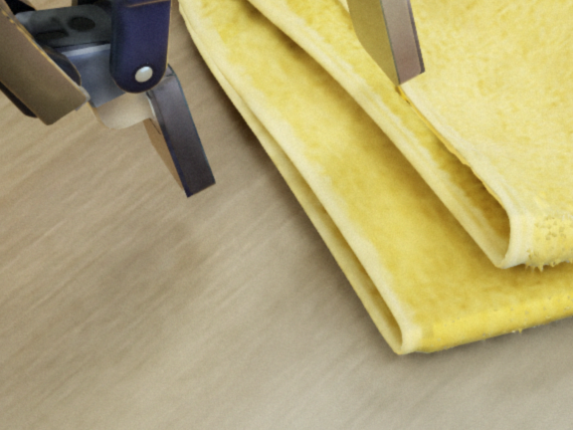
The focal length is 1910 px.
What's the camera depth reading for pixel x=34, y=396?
Estimated at 41.6 centimetres.
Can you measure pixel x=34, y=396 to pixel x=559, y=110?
About 13.8 centimetres.
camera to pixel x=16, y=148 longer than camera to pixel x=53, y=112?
yep
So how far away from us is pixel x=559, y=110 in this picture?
Depth: 44.7 centimetres.
